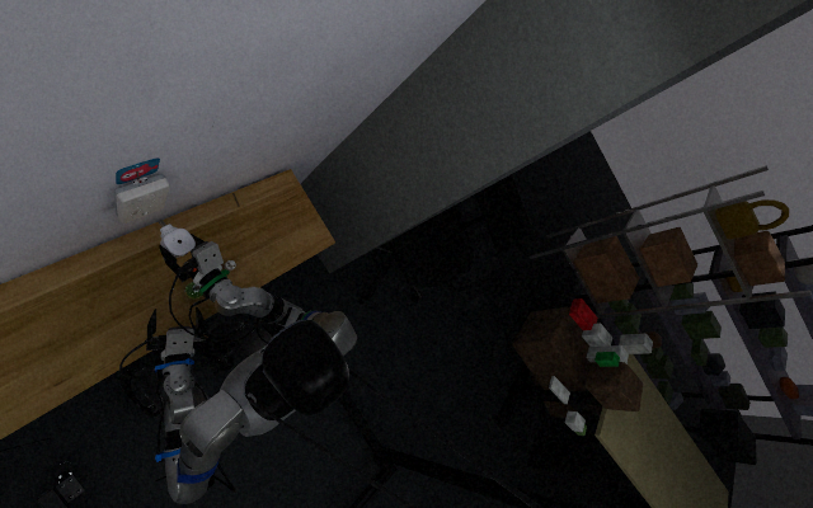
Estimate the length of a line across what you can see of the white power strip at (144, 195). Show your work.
True span ~ 10.6 cm
Edges: (115, 207), (168, 187)
Apparent span = sqrt((168 - 115)**2 + (207 - 187)**2) = 57 px
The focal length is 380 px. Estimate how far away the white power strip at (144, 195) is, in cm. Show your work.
Depth = focal length * true span / apparent span = 380 * 10.6 / 57 = 70.7 cm
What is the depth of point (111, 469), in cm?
136.4
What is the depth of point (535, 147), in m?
0.975
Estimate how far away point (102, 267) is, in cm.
94.9
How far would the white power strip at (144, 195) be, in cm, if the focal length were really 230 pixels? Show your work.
Depth = focal length * true span / apparent span = 230 * 10.6 / 57 = 42.8 cm
